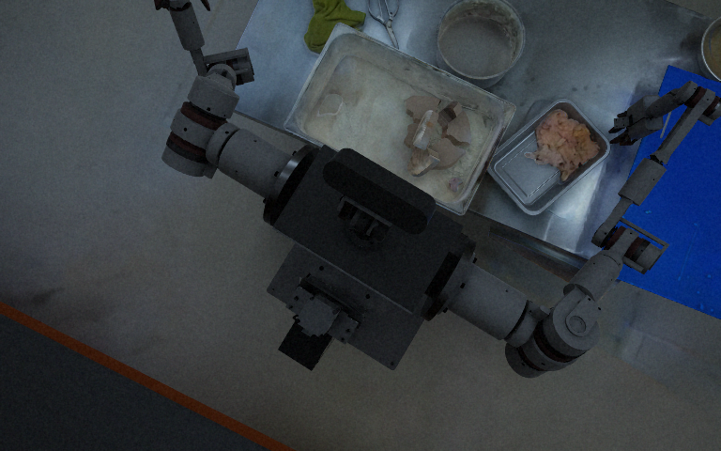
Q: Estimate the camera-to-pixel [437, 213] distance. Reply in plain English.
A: The camera is 819 millimeters from pixel [437, 213].
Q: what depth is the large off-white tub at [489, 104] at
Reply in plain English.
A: The depth is 1344 millimeters.
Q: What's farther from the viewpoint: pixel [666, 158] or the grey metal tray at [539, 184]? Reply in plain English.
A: That would be the grey metal tray at [539, 184].
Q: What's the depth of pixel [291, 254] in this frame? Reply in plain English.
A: The camera is 1886 millimeters from pixel [291, 254].
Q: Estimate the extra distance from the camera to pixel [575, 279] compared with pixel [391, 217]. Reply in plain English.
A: Close to 372 millimeters.
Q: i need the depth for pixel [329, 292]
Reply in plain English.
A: It's roughly 1079 millimeters from the lens.
